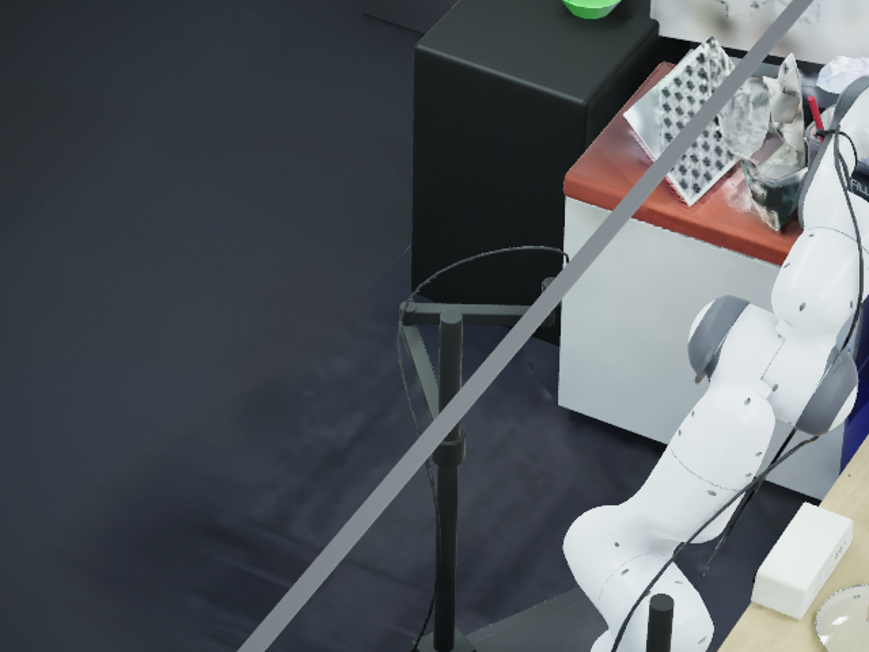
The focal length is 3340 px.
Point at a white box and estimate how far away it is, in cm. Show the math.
Position in the image: (809, 545)
Opposite edges: (775, 543), (828, 578)
Apparent size = √((828 - 775)² + (578 - 543)²) = 64 px
Physical size ≈ 9.2 cm
Depth = focal length · physical size / apparent size = 3340 · 9.2 / 64 = 480.1 cm
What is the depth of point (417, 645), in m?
4.561
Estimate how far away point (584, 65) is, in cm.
593.8
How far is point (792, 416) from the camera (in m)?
4.074
